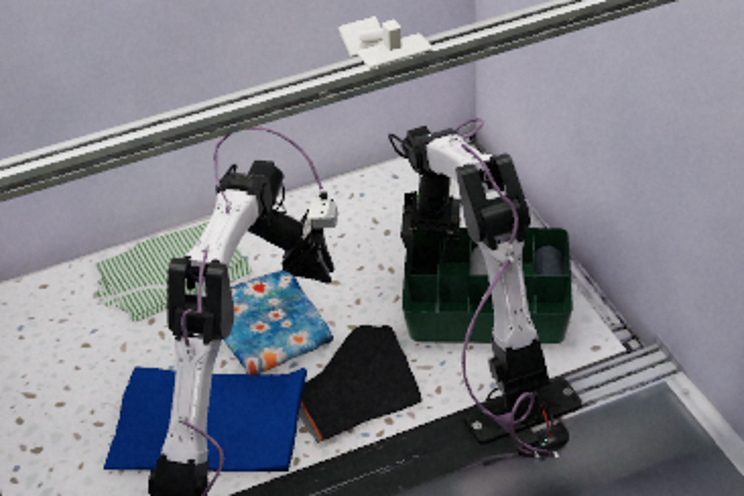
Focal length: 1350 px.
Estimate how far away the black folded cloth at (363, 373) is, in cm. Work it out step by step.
True size ≈ 20.9 cm
Edge pixels: (301, 399), (406, 357)
Apparent size = sqrt((406 - 301)^2 + (399 - 357)^2) = 113 px
Depth = focal length * true size / apparent size = 1350 * 20.9 / 113 = 249.7 cm
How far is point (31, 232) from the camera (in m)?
2.70
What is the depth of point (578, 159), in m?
2.56
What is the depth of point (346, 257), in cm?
270.0
